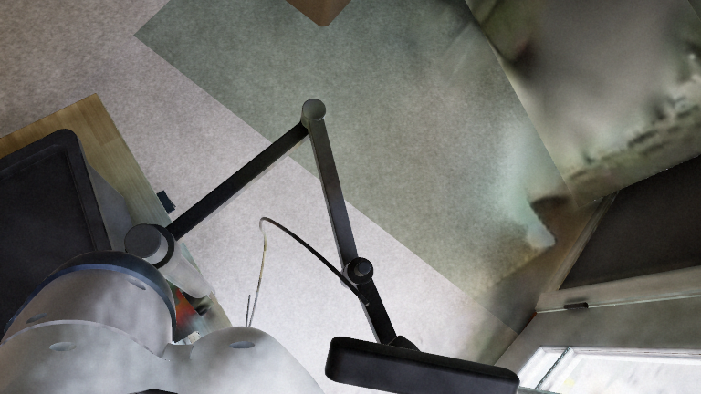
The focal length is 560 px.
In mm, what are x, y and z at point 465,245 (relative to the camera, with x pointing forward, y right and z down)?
(1772, 363, 154)

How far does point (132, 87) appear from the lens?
1.747 meters

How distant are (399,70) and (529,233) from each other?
684 mm

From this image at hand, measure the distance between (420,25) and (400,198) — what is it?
62.3 cm

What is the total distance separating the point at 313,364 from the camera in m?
1.620

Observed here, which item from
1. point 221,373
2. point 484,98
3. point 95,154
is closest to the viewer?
point 221,373

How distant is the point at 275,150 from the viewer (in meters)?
0.698

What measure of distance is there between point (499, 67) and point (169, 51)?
110.3cm

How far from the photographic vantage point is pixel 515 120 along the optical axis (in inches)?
75.00

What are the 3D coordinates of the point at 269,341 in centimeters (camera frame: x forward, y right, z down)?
(38.5, -5.5, 9.9)

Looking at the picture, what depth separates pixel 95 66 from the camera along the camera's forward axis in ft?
5.733

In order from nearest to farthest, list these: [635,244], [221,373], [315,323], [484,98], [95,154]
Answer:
[221,373] < [95,154] < [635,244] < [315,323] < [484,98]

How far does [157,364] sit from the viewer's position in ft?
1.182

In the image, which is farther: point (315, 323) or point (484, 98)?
point (484, 98)

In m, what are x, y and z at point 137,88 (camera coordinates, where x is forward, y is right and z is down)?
(1.748, -0.661, -0.335)

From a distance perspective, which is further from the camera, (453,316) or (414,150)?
(414,150)

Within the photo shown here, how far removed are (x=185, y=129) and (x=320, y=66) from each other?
0.482 meters

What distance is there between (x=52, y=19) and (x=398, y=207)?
123.4 cm

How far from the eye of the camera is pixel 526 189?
1.849 meters

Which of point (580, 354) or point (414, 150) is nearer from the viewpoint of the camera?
point (580, 354)

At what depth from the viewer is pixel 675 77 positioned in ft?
4.298

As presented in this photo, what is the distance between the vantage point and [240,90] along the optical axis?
1.794 m

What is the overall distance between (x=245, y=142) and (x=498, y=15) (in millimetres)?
923
